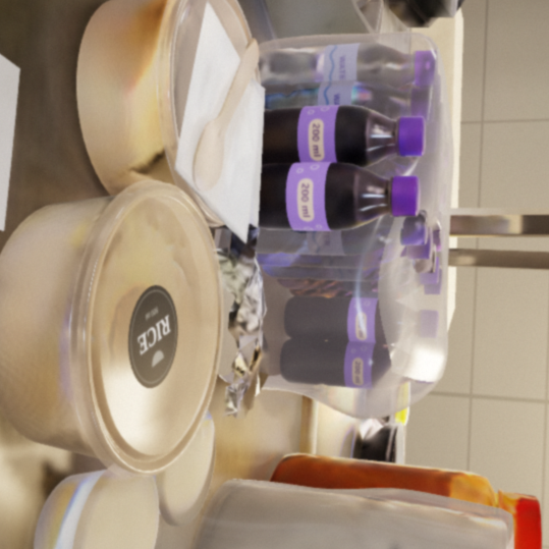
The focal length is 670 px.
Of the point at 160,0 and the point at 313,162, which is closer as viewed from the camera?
the point at 160,0

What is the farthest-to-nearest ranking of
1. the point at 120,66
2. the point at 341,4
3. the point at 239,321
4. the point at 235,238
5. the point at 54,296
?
the point at 341,4 → the point at 235,238 → the point at 239,321 → the point at 120,66 → the point at 54,296

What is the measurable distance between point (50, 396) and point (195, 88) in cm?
17.5

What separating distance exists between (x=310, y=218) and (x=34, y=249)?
0.725 feet

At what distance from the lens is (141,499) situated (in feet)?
1.208

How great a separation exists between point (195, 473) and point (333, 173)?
0.733 feet

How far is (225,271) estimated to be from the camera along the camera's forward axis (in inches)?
17.41

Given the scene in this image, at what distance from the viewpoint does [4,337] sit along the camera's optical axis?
29.5 centimetres

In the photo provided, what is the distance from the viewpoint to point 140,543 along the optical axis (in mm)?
368

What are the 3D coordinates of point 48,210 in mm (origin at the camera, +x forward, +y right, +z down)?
(329, -109, -31)

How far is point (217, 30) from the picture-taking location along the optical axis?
0.386 meters

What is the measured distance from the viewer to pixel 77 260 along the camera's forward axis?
0.948 feet

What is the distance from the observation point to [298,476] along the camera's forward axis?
2.220 ft

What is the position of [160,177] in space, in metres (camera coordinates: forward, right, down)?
(0.368, -0.062, -0.052)

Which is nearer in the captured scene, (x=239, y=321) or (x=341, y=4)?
(x=239, y=321)

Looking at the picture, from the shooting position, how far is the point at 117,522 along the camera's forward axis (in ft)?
1.133

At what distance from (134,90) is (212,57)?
0.180 ft
